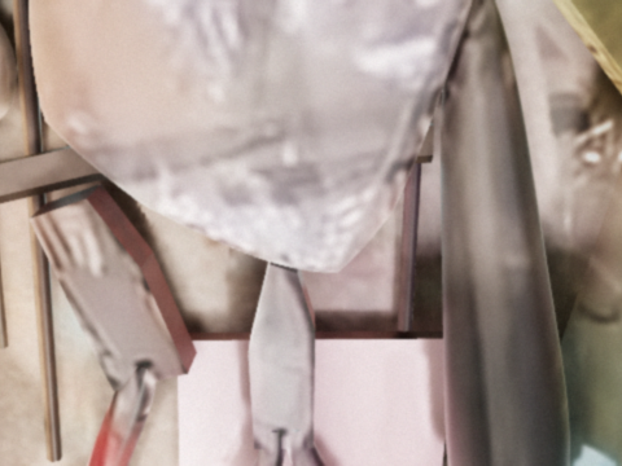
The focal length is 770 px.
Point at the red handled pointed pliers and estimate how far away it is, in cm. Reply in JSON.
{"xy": [271, 364], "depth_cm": 14.1}
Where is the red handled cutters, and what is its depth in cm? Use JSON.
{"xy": [88, 263], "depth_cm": 13.3}
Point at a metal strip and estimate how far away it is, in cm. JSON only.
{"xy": [53, 170], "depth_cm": 13.2}
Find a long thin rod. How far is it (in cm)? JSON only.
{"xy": [48, 396], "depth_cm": 15.2}
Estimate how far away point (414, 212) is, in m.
0.139
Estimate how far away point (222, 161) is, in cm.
12.3
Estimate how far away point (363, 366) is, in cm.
15.0
